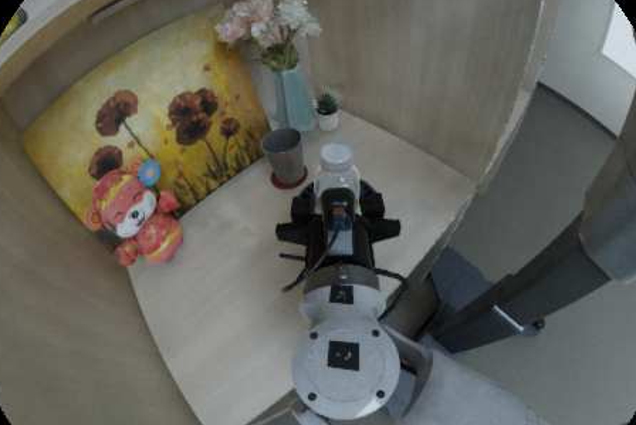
Query: Looking at this picture, how long is the grey mug at pixel (x=284, y=141)? I need it in mm. Don't use digits.
Result: one hundred twenty-four millimetres
Query: the small potted succulent at pixel (x=328, y=105) or the red plush toy at pixel (x=138, y=222) nearer to camera
Result: the red plush toy
Query: Quick check: how far is the small potted succulent at pixel (x=328, y=105) from the red plush toy at pixel (x=138, y=222)? I need it in mm. Don't use digits.
Result: five hundred fourteen millimetres
